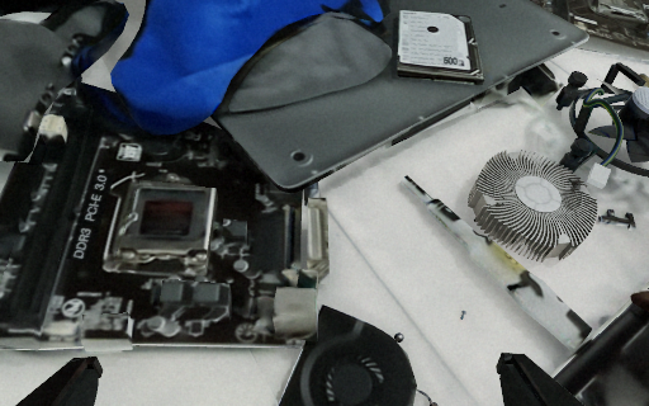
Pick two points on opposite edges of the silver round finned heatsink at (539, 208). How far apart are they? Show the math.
Physical size ≈ 8.3 cm
Endpoints: (478, 175), (588, 235)
Size in the image = √((588 - 478)² + (235 - 175)²) = 125 px
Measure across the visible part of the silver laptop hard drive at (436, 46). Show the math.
Physical size ≈ 6.7 cm
Endpoints: (398, 44), (478, 50)
Size in the image = √((478 - 398)² + (50 - 44)²) = 80 px
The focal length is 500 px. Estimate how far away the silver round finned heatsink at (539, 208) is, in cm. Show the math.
Depth = focal length · physical size / size in the image = 500 · 8.3 / 125 = 33.2 cm
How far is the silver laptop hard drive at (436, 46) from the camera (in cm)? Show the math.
Depth = focal length · physical size / size in the image = 500 · 6.7 / 80 = 41.9 cm
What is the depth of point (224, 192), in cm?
34.1
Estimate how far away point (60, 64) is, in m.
0.359
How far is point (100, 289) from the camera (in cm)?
28.1
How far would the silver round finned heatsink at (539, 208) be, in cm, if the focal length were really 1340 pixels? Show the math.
Depth = focal length · physical size / size in the image = 1340 · 8.3 / 125 = 89.0 cm
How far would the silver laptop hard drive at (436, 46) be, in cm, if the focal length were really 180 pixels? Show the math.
Depth = focal length · physical size / size in the image = 180 · 6.7 / 80 = 15.1 cm
